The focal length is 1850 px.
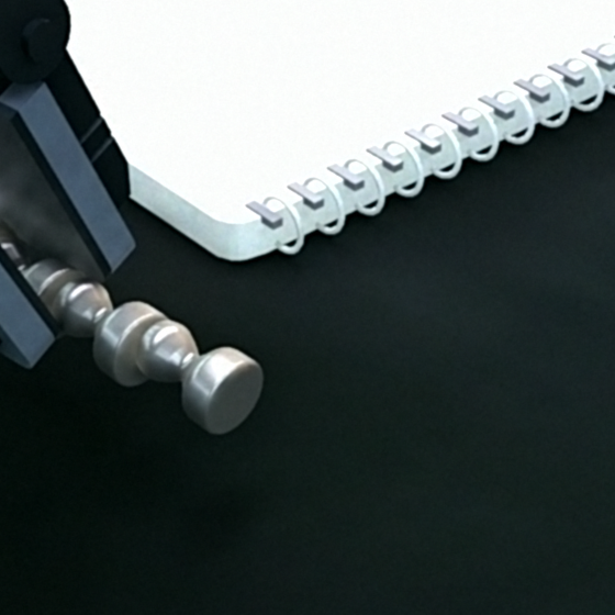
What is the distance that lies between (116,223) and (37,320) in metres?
0.02

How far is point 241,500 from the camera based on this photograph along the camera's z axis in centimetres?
24.8

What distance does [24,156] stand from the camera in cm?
23.3

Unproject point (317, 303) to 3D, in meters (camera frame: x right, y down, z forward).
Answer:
(0.002, -0.001, 0.284)

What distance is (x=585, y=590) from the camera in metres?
0.23

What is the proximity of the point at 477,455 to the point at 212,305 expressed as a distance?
52 mm

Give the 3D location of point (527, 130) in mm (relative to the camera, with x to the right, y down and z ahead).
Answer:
(38, -31, 326)

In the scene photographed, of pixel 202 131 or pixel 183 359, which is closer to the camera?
pixel 183 359

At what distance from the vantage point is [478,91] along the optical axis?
12.67 inches

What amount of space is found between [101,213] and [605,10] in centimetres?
13.6

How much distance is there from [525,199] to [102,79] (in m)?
0.08

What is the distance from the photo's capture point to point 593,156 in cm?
31.9

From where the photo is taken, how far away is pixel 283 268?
29.2 centimetres

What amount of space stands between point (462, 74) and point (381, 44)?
1.8 centimetres

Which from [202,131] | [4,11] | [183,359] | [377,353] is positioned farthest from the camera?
[202,131]

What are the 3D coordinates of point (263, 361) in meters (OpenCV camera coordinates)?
(-0.007, 0.008, 0.272)

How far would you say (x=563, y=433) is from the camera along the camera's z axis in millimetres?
259

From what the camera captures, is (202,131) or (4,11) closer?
(4,11)

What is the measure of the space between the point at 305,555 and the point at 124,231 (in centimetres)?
5.1

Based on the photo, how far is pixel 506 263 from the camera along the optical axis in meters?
0.29

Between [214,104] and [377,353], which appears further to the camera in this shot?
[214,104]

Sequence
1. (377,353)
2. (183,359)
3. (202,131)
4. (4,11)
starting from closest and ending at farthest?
1. (4,11)
2. (183,359)
3. (377,353)
4. (202,131)

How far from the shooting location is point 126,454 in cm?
25.5
